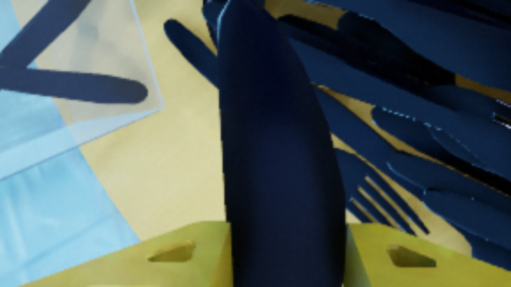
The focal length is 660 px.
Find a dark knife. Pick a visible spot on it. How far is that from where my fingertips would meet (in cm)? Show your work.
Where the fingertips would meet: pixel (285, 248), depth ≈ 9.6 cm
Dark knife: pixel (291, 173), depth ≈ 8.5 cm
Ahead = object depth - fingertip depth = 8.5 - 9.6 = -1.1 cm
Right of the fingertips ≈ 0.0 cm
Down from the fingertips ≈ -1.3 cm
Distance = √(ahead² + right² + down²) = √((-1.1)² + 0.0² + (-1.3)²) = 1.7 cm
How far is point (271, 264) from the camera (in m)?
0.094
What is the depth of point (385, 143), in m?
0.249
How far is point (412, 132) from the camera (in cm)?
23.9
